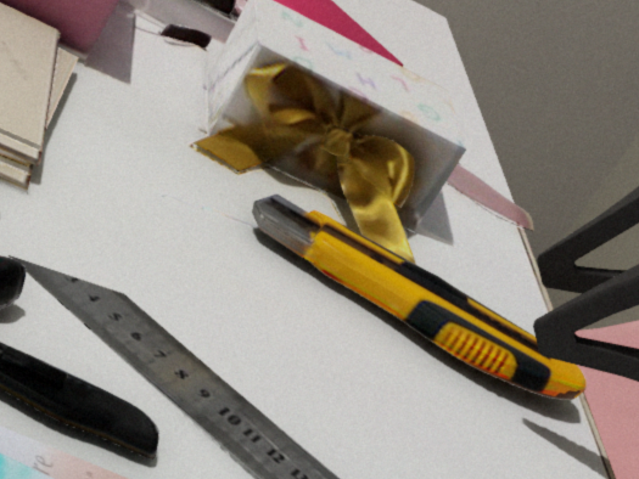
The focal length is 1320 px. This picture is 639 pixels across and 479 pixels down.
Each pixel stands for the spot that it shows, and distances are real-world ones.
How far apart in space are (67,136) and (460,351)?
17.7 centimetres

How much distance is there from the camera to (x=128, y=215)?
1.643 feet

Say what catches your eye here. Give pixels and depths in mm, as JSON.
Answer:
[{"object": "pink ribbon", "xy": [497, 204], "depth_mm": 695}, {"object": "lettered gift box", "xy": [324, 122], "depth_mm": 583}, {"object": "steel ruler", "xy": [269, 445], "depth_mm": 429}, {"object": "yellow utility knife", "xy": [511, 359], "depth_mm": 526}]

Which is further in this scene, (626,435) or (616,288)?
(626,435)

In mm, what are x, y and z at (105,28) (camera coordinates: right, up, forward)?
(-100, 99, 625)

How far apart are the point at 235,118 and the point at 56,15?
0.087 metres

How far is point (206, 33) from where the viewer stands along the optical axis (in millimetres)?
664

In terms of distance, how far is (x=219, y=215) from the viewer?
0.537 meters

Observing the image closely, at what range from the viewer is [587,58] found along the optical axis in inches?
79.57

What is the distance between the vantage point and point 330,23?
773mm

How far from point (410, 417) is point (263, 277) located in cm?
7.9

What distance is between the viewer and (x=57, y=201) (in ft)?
1.588

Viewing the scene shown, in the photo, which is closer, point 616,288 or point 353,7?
point 616,288

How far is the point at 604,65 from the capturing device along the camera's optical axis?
202.8cm

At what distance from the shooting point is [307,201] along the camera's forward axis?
1.931 feet

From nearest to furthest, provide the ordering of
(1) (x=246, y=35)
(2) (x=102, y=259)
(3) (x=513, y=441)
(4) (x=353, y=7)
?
(2) (x=102, y=259), (3) (x=513, y=441), (1) (x=246, y=35), (4) (x=353, y=7)

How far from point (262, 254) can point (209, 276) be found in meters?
0.039

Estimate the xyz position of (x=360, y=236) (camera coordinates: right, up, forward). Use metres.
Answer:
(0.017, 0.001, 0.547)
